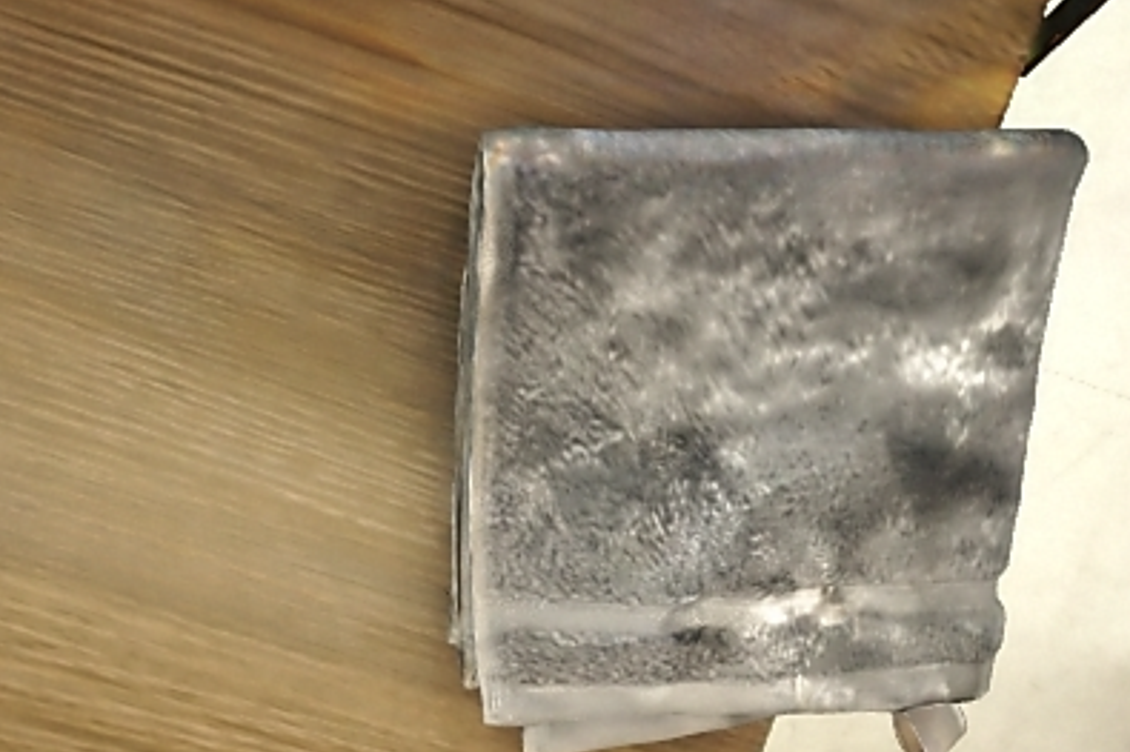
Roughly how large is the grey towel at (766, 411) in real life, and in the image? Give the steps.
True size ≈ 16.5 cm
Endpoints: (756, 720), (777, 128)
Size in the image = sqrt((777 - 756)^2 + (720 - 128)^2) = 592 px
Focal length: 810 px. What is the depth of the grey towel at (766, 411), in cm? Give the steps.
Depth = focal length * true size / size in the image = 810 * 16.5 / 592 = 22.6 cm
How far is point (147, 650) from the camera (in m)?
0.242
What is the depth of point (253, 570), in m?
0.241
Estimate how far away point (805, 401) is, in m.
0.220
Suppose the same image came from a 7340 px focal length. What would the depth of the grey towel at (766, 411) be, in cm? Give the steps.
Depth = focal length * true size / size in the image = 7340 * 16.5 / 592 = 204.6 cm
